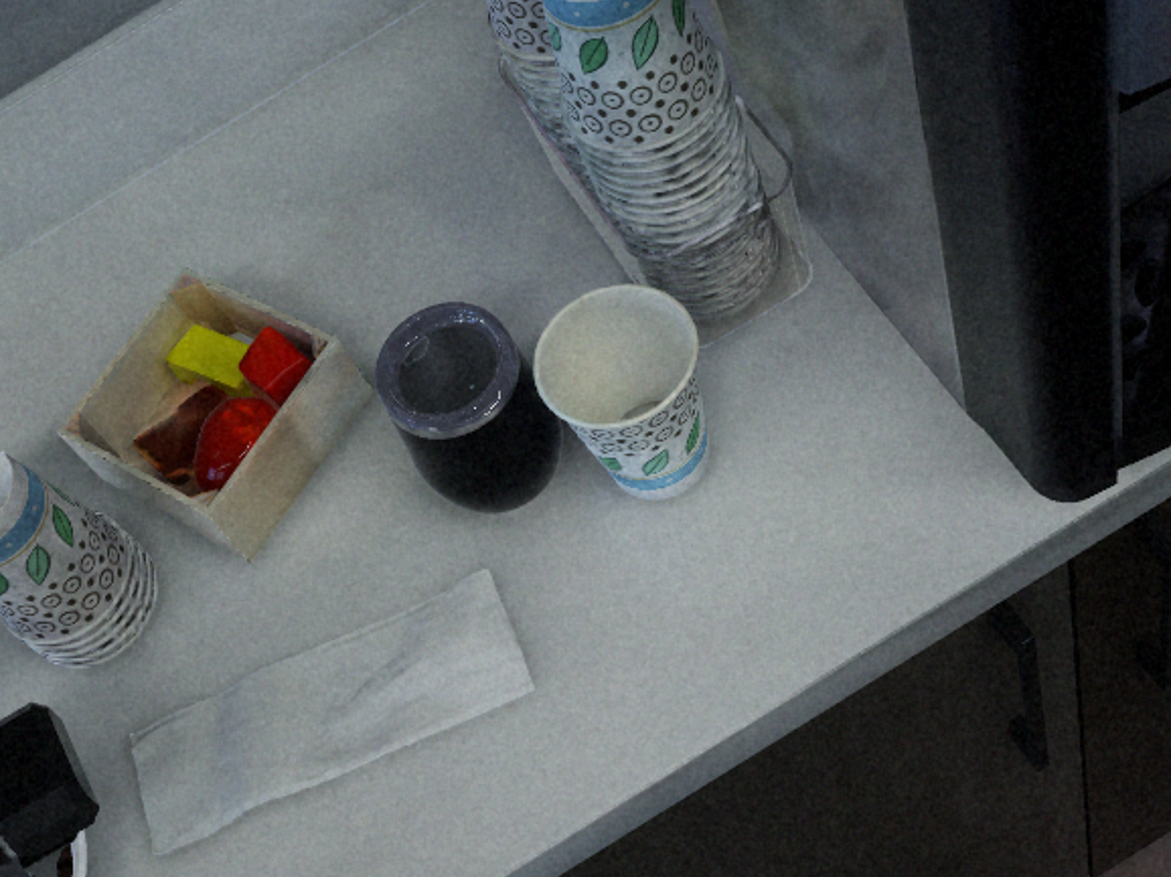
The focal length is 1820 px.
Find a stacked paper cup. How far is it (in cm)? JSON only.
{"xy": [673, 73], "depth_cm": 90.8}
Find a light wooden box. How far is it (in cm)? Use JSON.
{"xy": [138, 395], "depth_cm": 115.4}
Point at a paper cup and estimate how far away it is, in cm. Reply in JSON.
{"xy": [65, 562], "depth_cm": 102.6}
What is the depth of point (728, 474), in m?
1.034
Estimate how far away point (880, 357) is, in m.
1.043
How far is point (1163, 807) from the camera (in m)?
1.527
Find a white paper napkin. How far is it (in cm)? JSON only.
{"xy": [353, 715], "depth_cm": 102.4}
